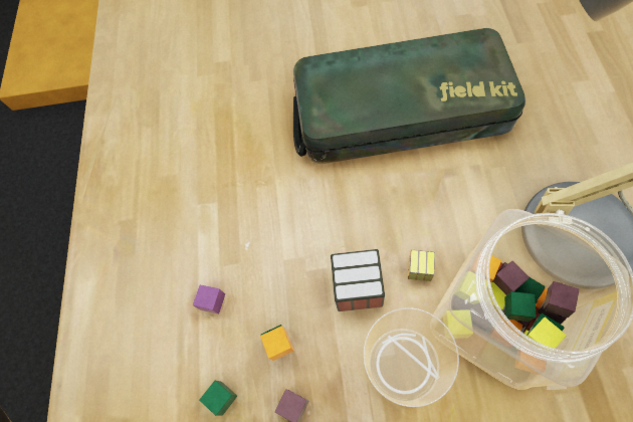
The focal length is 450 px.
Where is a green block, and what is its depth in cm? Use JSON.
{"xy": [519, 306], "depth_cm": 48.1}
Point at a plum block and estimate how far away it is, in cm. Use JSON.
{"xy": [563, 296], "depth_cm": 45.7}
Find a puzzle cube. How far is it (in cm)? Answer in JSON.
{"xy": [355, 267], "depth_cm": 50.8}
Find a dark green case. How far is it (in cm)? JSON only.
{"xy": [360, 81], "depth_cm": 59.9}
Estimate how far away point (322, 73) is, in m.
0.608
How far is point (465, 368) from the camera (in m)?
0.510
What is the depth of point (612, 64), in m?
0.672
